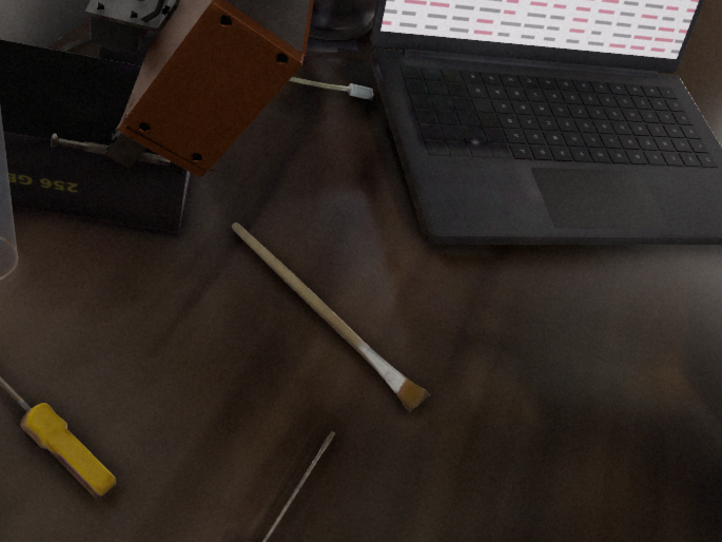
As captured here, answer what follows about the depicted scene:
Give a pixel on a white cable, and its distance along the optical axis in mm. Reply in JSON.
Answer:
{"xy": [366, 94], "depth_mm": 688}

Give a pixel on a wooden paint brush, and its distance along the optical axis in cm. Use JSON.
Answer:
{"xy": [405, 392], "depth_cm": 50.1}

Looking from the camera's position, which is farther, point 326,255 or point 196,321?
point 326,255

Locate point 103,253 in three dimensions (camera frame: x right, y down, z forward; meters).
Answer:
(-0.162, -0.011, 0.519)

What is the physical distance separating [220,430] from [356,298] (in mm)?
136

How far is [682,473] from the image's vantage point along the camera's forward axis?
1.708 feet

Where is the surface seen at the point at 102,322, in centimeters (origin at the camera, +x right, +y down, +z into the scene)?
(-15.2, 3.0, 48.5)

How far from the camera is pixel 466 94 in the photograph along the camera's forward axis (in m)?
0.693

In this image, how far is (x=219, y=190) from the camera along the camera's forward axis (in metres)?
0.581

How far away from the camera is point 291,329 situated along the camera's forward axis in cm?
51.7

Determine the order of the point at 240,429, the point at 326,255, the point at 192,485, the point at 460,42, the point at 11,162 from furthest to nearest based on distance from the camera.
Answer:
the point at 460,42 → the point at 326,255 → the point at 11,162 → the point at 240,429 → the point at 192,485

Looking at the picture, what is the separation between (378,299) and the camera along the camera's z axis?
1.810 feet

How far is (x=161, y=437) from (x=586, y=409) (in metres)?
0.269

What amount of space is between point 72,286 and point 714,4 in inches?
33.59

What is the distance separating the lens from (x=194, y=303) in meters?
0.511

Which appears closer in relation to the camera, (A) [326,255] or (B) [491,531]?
(B) [491,531]

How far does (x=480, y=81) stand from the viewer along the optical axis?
0.708 meters

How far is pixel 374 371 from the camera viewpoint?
1.680 feet

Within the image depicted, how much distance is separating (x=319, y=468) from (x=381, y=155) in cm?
28.1
